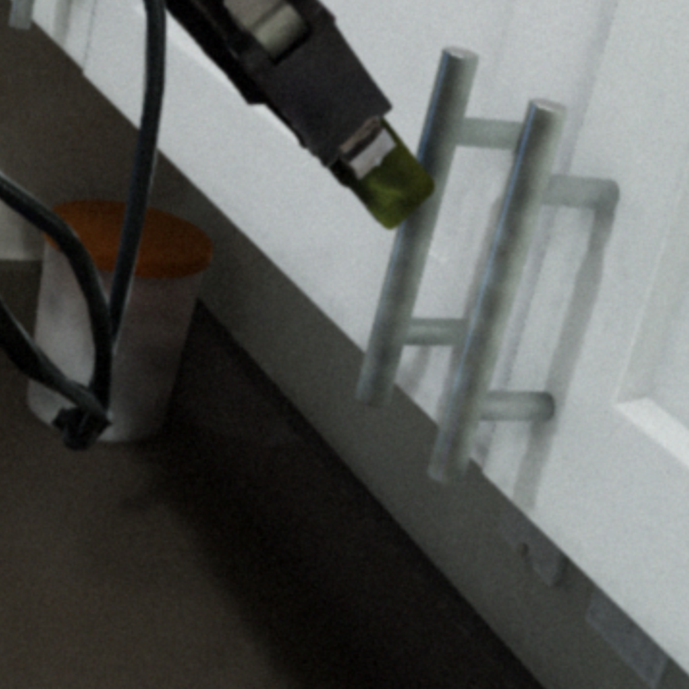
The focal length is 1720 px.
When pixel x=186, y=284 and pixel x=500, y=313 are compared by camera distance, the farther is pixel x=186, y=284.
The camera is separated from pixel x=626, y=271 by 0.54 m.
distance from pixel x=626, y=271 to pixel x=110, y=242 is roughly 1.00 m
